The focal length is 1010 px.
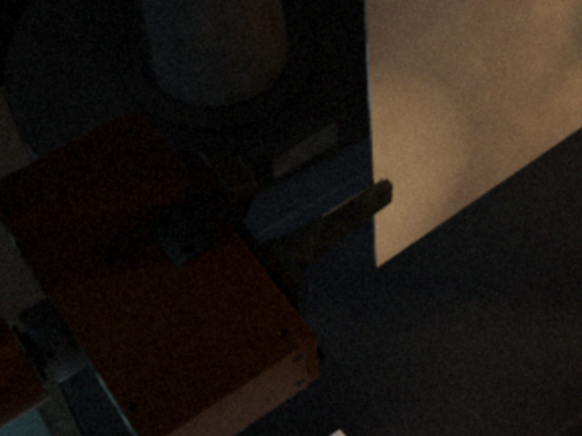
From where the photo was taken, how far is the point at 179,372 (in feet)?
1.427

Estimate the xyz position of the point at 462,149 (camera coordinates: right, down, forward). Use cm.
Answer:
(9.7, -3.9, 56.1)

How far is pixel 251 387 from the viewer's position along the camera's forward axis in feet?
1.433

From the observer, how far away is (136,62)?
134.0 centimetres

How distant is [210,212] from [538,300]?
0.277 metres

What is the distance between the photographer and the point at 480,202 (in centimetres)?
68.6

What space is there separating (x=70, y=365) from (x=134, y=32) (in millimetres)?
967

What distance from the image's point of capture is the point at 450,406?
0.610 meters

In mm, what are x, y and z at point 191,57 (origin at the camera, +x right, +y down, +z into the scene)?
(-118, -193, 1225)

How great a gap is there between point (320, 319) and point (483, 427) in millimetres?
122

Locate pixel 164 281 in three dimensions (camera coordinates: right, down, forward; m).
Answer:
(-0.055, 0.028, 0.458)

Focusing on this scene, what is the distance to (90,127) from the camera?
4.262ft

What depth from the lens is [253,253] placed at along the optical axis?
468 mm

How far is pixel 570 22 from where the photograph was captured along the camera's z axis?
0.534 m

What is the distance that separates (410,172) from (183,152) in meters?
0.124

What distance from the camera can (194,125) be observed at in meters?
1.280
